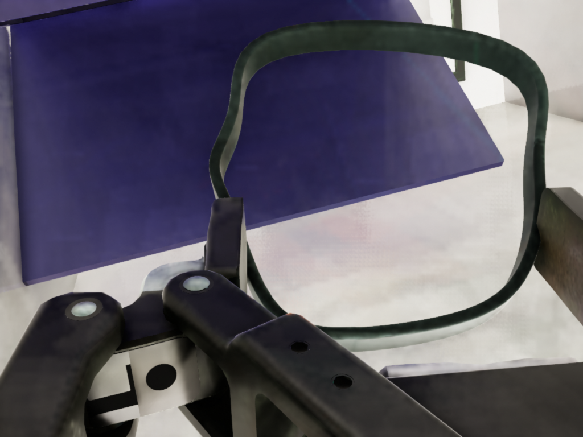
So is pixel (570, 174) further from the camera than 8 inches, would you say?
Yes
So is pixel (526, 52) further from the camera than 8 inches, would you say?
Yes
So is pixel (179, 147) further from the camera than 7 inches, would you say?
Yes
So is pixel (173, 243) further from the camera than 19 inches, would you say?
No
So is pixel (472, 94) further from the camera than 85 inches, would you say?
No
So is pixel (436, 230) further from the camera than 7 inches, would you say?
Yes
